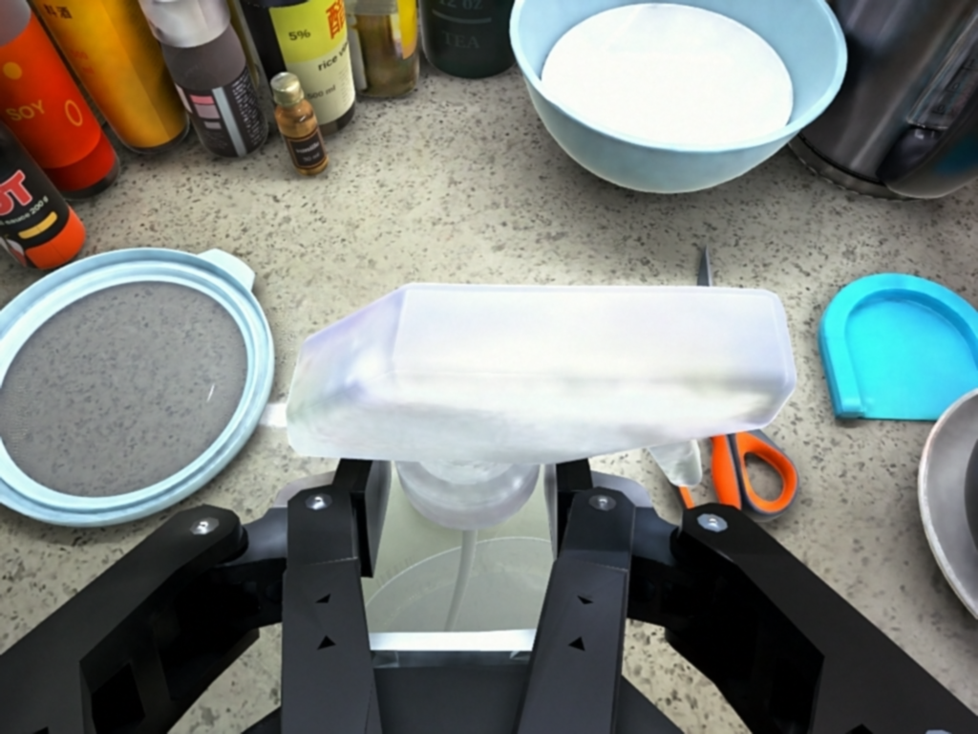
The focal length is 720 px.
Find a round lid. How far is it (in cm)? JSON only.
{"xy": [165, 339], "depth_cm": 46.5}
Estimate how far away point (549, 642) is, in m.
0.096
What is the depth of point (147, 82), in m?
0.495
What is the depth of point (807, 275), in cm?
49.7
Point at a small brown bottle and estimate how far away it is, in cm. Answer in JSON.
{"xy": [313, 159], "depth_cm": 52.3}
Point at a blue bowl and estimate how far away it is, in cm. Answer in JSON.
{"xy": [789, 31], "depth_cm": 51.1}
